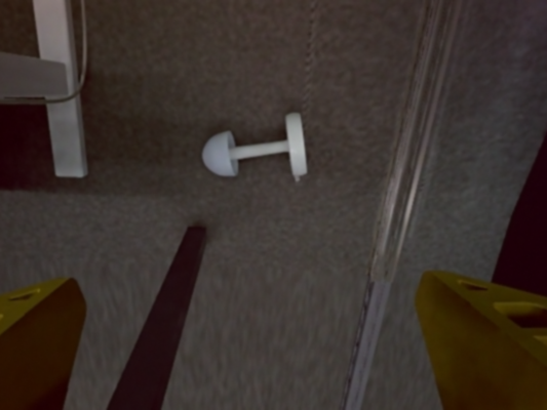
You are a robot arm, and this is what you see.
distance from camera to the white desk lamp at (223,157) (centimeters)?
around 63.0 cm
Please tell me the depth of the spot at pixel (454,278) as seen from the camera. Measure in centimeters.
around 9.0 cm
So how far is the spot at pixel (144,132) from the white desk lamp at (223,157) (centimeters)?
around 19.2 cm
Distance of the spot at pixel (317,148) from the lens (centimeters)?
around 72.6 cm
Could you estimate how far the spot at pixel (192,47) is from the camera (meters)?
around 0.647 m
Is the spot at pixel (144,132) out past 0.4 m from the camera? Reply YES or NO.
YES
